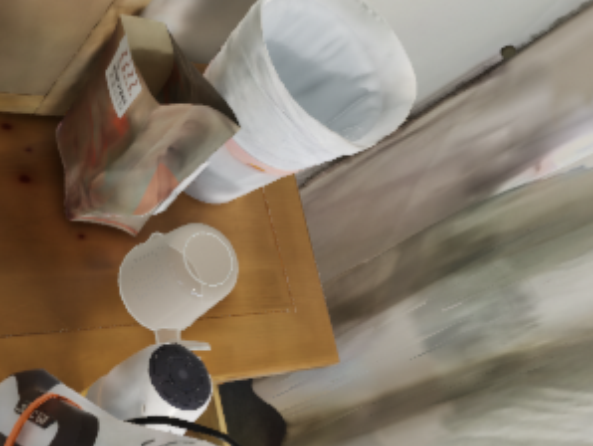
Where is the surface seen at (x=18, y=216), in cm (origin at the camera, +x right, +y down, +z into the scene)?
(-35.4, -0.9, 116.3)

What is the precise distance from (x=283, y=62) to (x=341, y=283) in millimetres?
888

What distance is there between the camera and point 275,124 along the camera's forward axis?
1111 mm

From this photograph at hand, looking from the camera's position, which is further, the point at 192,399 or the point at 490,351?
the point at 490,351

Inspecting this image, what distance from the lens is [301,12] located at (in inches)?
47.97

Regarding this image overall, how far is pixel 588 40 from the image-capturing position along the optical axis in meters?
1.59

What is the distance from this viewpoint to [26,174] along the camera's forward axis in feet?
3.91

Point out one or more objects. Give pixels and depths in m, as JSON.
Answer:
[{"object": "crumpled bag", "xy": [108, 146], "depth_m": 1.099}, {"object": "plastic measuring jug", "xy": [166, 299], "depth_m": 1.163}]

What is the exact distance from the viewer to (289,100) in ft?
3.52

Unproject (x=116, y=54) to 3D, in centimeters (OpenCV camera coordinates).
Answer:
(-21.1, -19.7, 106.5)

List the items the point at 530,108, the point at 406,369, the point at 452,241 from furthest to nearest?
the point at 406,369 → the point at 452,241 → the point at 530,108

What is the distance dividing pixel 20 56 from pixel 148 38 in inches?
6.15

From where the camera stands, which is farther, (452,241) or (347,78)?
(452,241)

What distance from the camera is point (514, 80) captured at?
5.628 feet

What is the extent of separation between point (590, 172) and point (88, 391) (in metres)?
1.02

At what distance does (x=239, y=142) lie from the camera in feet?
3.87

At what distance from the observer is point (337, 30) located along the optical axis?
1.24 meters

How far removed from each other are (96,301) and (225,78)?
334 millimetres
